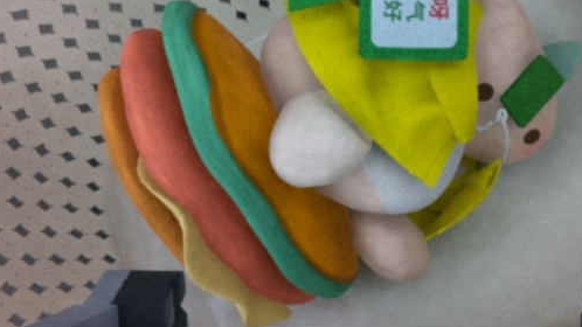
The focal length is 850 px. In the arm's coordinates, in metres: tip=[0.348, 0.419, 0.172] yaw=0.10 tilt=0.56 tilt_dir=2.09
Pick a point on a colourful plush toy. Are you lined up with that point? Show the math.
Colourful plush toy: at (237, 133)
Where the gripper would land: (490, 314)
Gap right in the picture: about -0.062 m
Gap up in the picture: about 0.052 m
Picture right, in the arm's axes = (cos(yaw), sin(yaw)) = (cos(0.10), sin(0.10)) = (0.995, 0.100)
Picture up, in the arm's axes = (-sin(yaw), cos(yaw)) = (-0.100, 0.995)
Move = gap right * picture right + gap up * picture up = -0.062 * (0.995, 0.100) + 0.052 * (-0.100, 0.995) = (-0.067, 0.046) m
New position = tip + move = (0.348, 0.419) + (-0.067, 0.046) = (0.281, 0.465) m
Distance to move = sqrt((-0.067)^2 + 0.046^2) = 0.081 m
Lined up (within 0.02 m)? 0.081 >= 0.02, so no
